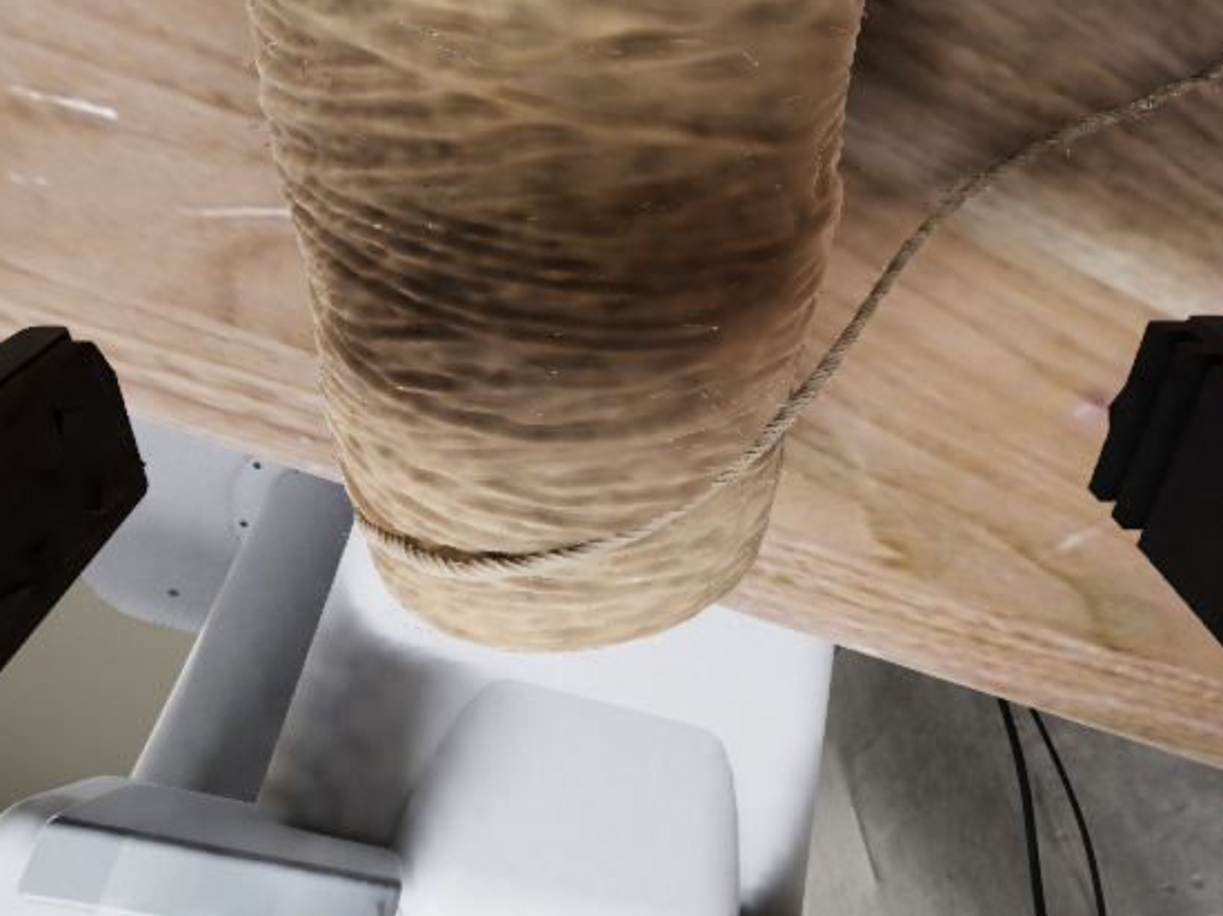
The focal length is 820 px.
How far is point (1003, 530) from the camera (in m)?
0.193
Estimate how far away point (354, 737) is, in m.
0.415
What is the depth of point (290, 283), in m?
0.155
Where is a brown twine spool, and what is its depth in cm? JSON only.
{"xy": [643, 98], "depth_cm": 7.3}
